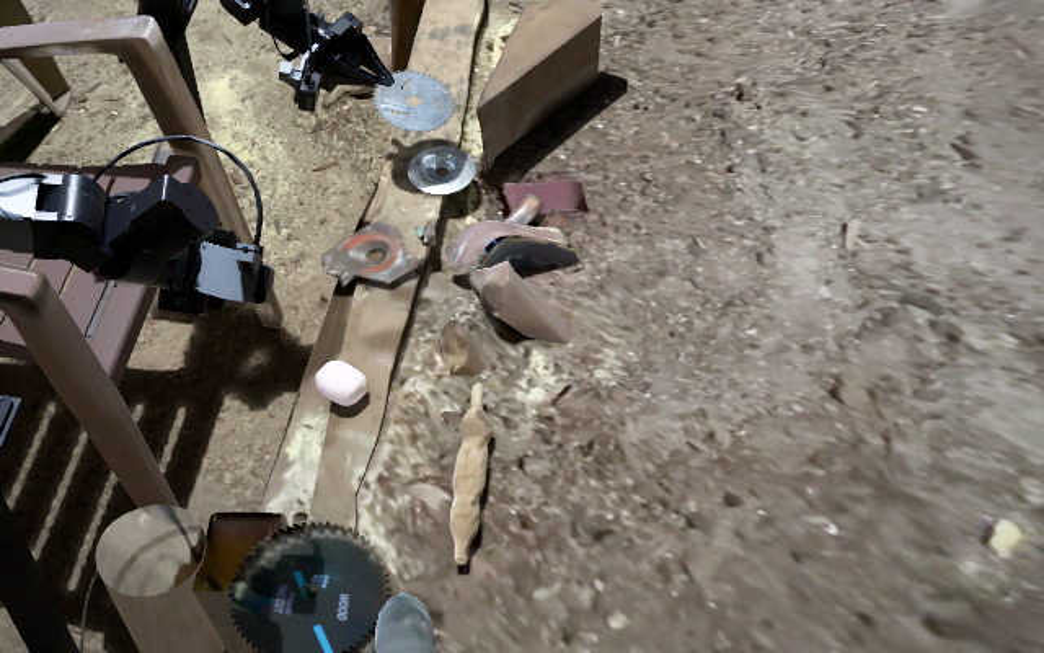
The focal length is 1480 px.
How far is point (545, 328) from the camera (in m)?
1.88
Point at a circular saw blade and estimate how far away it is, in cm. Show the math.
Location: (420, 116)
Edges: (373, 102), (455, 102)
Apparent size = 455 − 373 = 82 px
True size ≈ 11.2 cm
Depth = focal length × true size / apparent size = 1480 × 11.2 / 82 = 202.1 cm
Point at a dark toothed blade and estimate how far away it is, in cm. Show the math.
Location: (325, 560)
Edges: (230, 586), (389, 586)
Apparent size = 389 − 230 = 159 px
True size ≈ 17.7 cm
Depth = focal length × true size / apparent size = 1480 × 17.7 / 159 = 164.8 cm
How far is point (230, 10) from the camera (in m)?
2.06
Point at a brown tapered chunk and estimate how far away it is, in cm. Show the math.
Location: (511, 302)
Edges: (481, 269), (549, 342)
Apparent size = √((549 − 481)² + (342 − 269)²) = 100 px
True size ≈ 13.0 cm
Depth = focal length × true size / apparent size = 1480 × 13.0 / 100 = 192.4 cm
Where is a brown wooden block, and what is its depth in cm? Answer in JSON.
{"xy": [535, 44], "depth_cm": 209.7}
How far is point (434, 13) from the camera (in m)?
2.29
